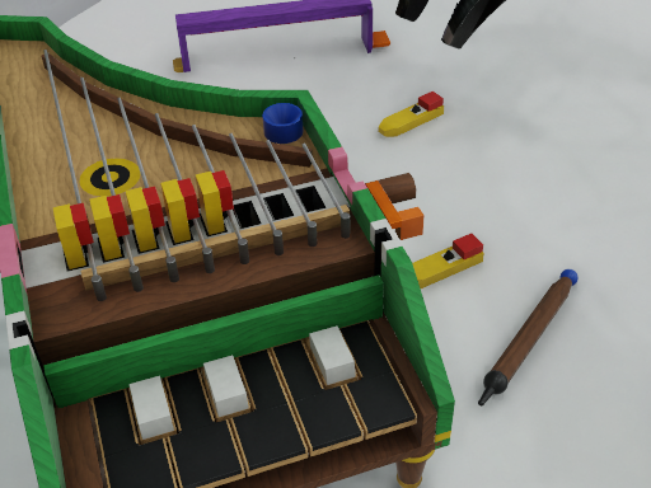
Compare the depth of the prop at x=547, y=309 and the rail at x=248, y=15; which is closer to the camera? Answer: The closer one is the prop.
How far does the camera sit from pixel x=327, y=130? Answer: Close to 46.9 centimeters.
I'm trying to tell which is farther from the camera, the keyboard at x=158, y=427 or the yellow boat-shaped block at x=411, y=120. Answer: My answer is the yellow boat-shaped block.
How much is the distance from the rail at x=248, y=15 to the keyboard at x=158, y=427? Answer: 41.9 centimeters
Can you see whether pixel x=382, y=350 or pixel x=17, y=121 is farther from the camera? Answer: Pixel x=17, y=121 is further.
